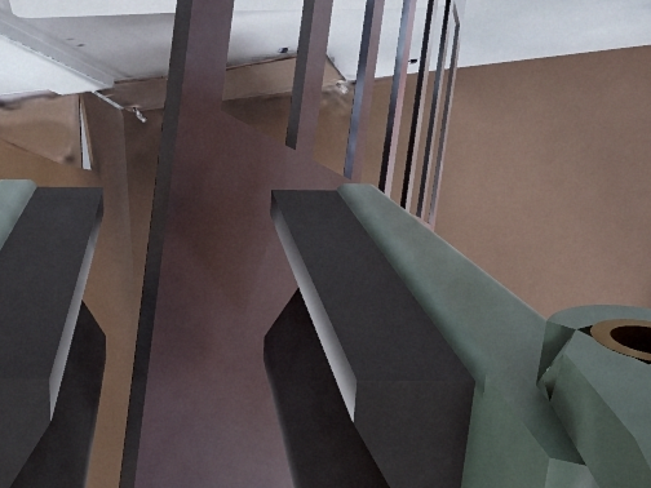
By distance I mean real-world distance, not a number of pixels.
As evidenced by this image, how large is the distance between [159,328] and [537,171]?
2.296ft

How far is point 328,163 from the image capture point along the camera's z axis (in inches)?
30.99

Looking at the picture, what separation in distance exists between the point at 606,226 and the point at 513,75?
0.142 m

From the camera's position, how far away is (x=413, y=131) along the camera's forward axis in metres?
0.264

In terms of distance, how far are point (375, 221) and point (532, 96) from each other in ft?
2.290

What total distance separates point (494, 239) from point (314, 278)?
700 mm

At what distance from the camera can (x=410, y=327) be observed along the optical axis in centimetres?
6.6

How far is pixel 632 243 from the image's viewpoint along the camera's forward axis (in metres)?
0.742

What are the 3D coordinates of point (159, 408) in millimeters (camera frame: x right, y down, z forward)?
(-16, 16, 87)

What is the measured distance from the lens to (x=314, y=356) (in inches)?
3.58

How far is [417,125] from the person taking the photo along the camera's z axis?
10.47 inches

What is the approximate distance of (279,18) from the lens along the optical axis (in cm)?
59.4

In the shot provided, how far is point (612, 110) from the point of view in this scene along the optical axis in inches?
29.46

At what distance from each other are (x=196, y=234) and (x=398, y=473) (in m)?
0.041

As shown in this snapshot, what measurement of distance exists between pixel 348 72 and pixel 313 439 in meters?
0.691

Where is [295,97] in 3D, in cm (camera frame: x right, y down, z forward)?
(-0.4, -2.1, 12.9)

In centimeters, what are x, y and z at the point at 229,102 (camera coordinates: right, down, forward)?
(-8.7, -12.7, 80.5)

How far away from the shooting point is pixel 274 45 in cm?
65.7
